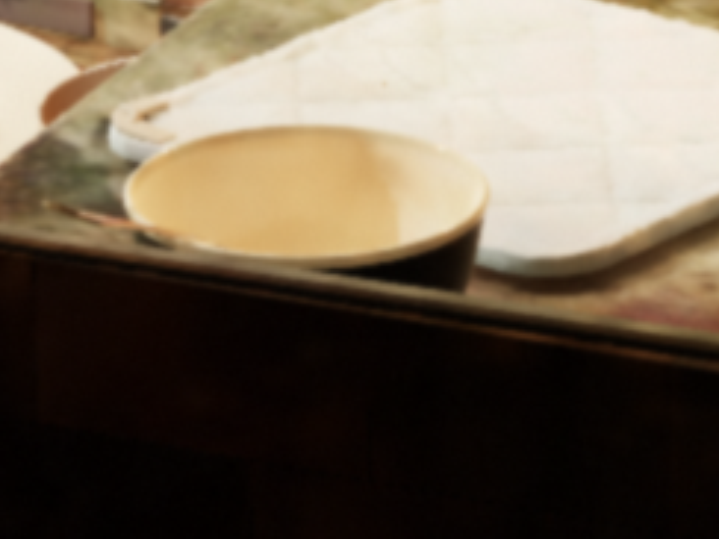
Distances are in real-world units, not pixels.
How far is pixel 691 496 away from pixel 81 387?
19.1 centimetres

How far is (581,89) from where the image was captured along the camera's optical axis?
2813mm

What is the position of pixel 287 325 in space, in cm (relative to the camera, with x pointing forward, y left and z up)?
(236.4, 2.1, -1.6)

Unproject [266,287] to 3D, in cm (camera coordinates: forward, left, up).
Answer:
(236.7, 2.6, -0.5)

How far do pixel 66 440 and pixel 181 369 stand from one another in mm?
47

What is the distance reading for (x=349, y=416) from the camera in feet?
7.76

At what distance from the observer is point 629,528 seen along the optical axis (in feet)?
7.67

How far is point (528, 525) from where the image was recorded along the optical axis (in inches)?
92.63

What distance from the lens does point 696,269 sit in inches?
105.89

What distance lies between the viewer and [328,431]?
2.37 m

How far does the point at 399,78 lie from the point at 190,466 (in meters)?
0.45

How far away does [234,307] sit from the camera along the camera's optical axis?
7.773ft

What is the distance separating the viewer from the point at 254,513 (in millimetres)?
2391

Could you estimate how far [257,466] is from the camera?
7.825 ft

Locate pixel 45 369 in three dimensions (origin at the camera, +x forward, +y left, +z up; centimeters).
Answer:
(240.4, 9.1, -2.9)
